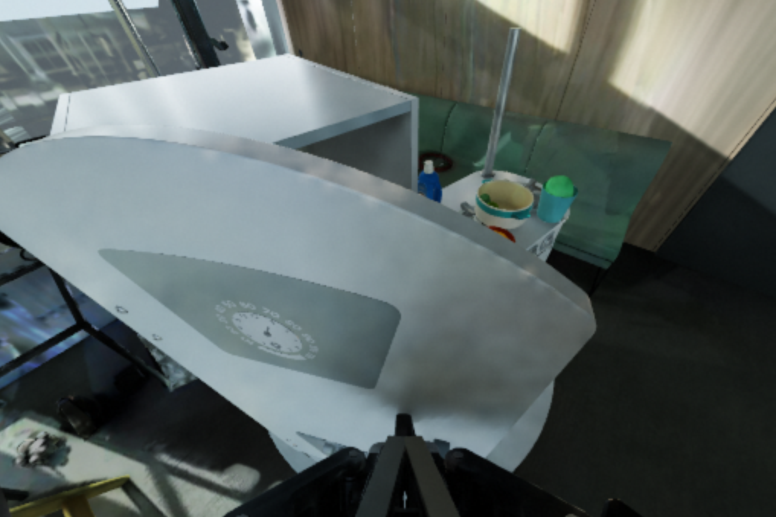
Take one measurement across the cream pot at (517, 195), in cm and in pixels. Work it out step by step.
True span ≈ 11.7 cm
Opposite edges: (475, 198), (530, 209)
Span in pixels = sqrt((530 - 475)^2 + (209 - 198)^2) = 56 px
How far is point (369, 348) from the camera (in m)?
0.12
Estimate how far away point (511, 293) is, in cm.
7.8
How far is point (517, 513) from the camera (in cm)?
10.4
